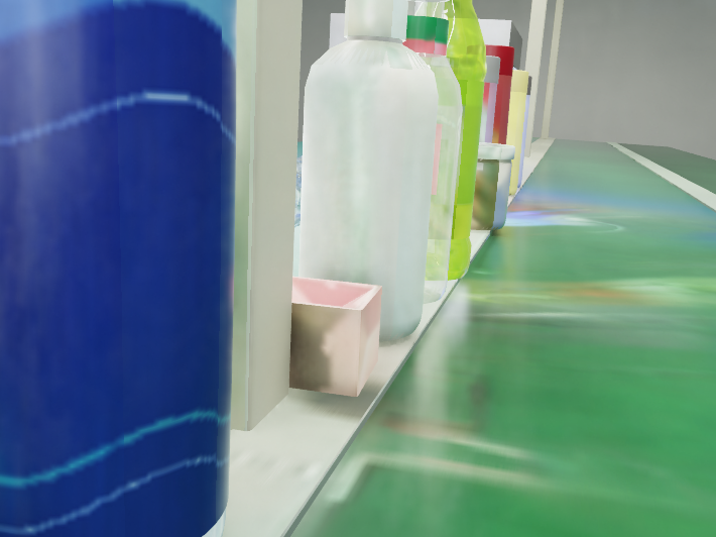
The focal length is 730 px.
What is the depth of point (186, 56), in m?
0.14
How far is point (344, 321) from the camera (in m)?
0.30
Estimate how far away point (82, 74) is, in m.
0.13
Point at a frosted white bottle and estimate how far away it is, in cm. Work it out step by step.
Location: (353, 94)
Edges: (301, 183), (431, 193)
Size in pixels = sqrt((431 - 301)**2 + (193 - 183)**2) = 130 px
True size ~ 6.6 cm
Depth = focal length * true size / size in pixels = 730 * 6.6 / 130 = 37.1 cm
